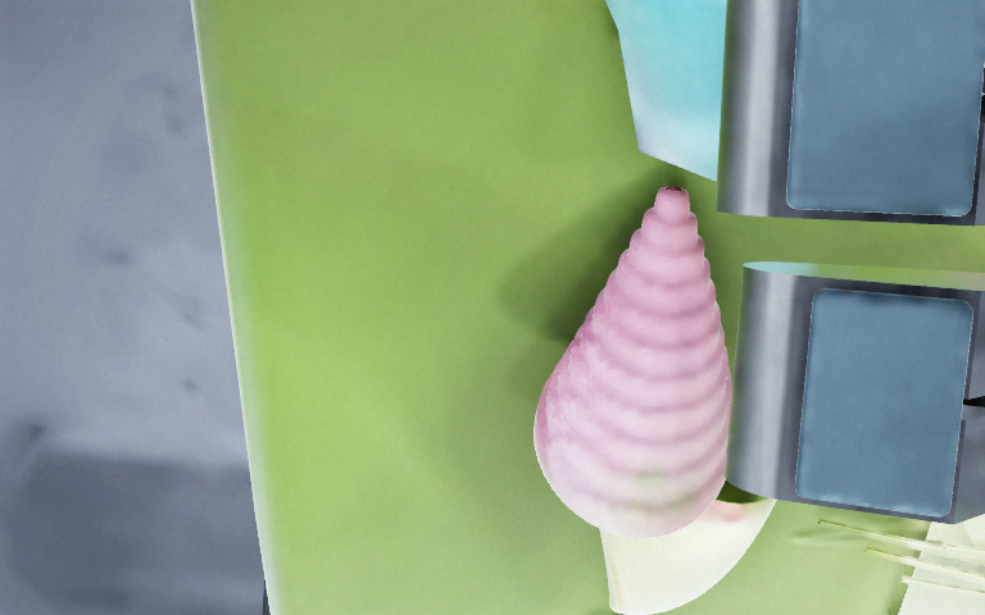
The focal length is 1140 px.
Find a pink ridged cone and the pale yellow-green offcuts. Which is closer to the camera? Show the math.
Pink ridged cone: at (663, 386), depth ≈ 21.9 cm
Pale yellow-green offcuts: at (970, 552), depth ≈ 29.3 cm
Comparison: 21.9 < 29.3
Answer: pink ridged cone
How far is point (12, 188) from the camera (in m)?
1.248
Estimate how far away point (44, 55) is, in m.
1.125
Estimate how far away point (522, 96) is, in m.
0.206
